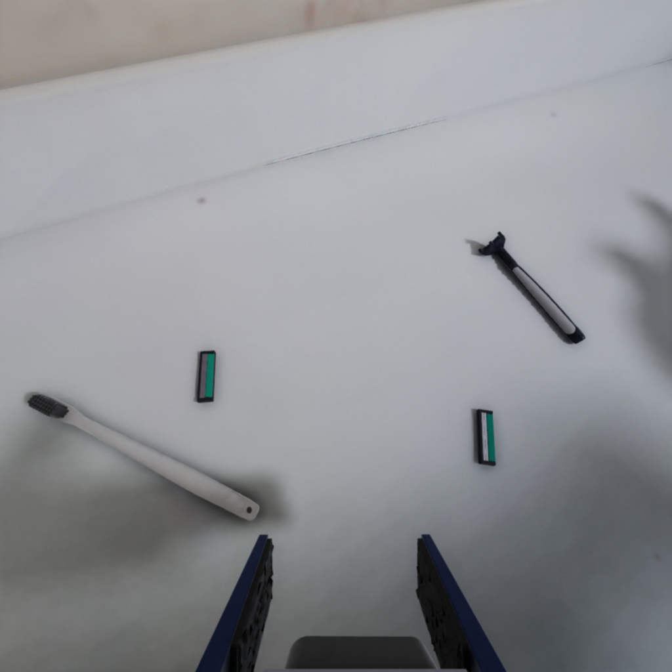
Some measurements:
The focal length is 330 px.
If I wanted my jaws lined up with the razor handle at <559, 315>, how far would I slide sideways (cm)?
right 18 cm
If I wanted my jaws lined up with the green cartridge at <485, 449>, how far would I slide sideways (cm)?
right 10 cm
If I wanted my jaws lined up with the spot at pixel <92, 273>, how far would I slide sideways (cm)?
left 20 cm
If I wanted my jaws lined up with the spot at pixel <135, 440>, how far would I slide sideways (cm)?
left 14 cm
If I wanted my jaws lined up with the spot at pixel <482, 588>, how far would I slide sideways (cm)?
right 9 cm
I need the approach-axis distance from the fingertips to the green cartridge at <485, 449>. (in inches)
3 in
